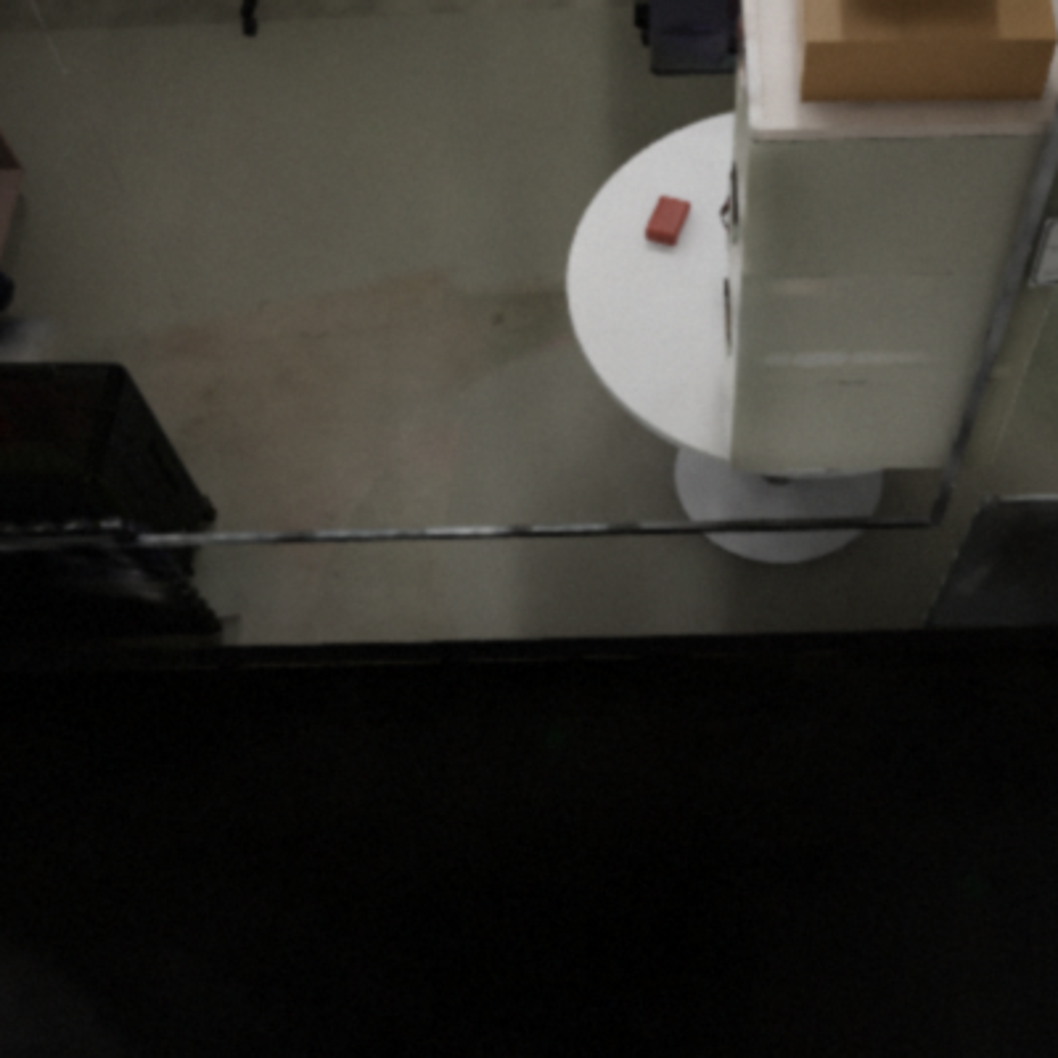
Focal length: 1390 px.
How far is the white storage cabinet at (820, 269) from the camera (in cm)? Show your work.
Real span ≈ 41.7 cm
Edges: (727, 241), (988, 321)
Span in the image = √((988 - 727)² + (321 - 241)²) = 273 px
Distance = focal length · real span / span in the image = 1390 · 41.7 / 273 = 212.3 cm
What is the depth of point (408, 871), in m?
2.906
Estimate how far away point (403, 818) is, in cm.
296.3
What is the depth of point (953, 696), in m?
3.043
